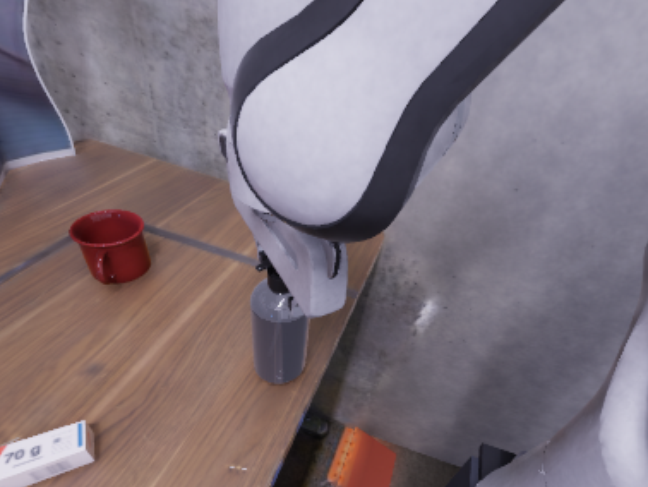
Give me a length estimate for the red cup. (in inches) Approximately 4.5 in.
